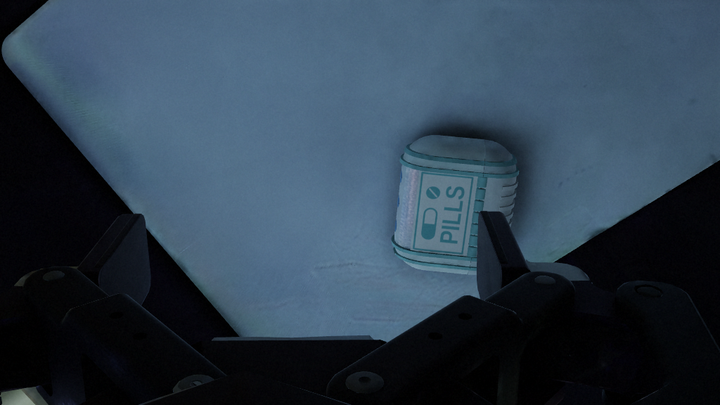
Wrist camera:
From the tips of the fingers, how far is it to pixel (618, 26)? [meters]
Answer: 0.145m.
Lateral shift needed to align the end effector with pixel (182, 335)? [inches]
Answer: Best guess: 2.5in to the left.
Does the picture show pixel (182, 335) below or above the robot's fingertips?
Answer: Pixel (182, 335) appears below the robot's fingertips in the picture.
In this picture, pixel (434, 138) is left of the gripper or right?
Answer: Confirmed: right.
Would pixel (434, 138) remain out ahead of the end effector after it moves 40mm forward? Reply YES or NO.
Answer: YES.
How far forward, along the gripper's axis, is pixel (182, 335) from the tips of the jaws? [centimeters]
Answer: Around 8.8cm to go.
